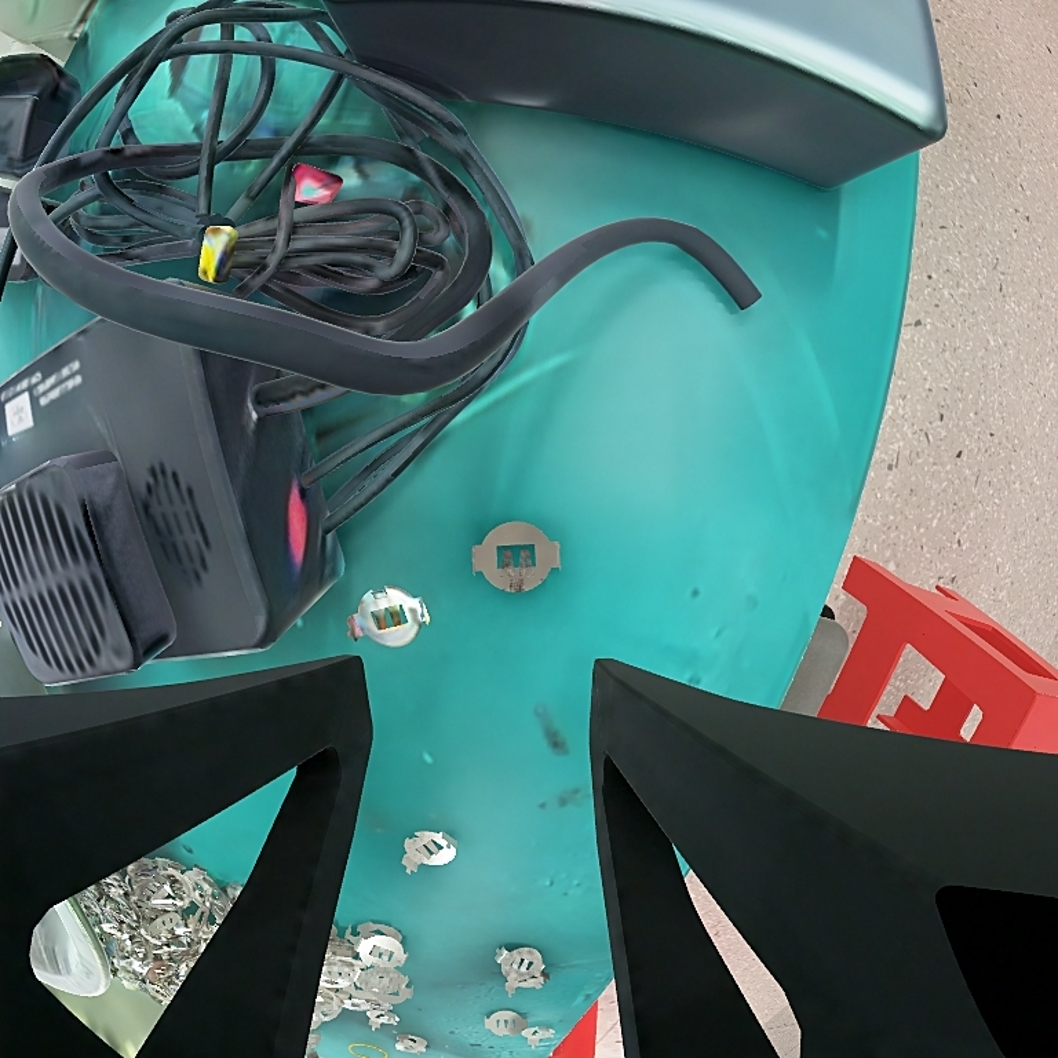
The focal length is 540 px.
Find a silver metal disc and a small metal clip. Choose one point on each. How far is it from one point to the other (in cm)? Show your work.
Silver metal disc: at (413, 608), depth ~ 13.8 cm
Small metal clip: at (526, 575), depth ~ 12.7 cm
Offset across the image ~ 3.1 cm
Depth offset = 13.8 - 12.7 = 1.1 cm
Total distance = sqrt(offset across the image**2 + depth offset**2) = sqrt(3.1**2 + 1.1**2) = 3.3 cm
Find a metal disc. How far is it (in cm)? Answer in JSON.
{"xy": [451, 843], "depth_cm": 15.5}
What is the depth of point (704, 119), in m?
0.094
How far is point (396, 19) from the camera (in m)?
0.069
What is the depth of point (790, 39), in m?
0.061
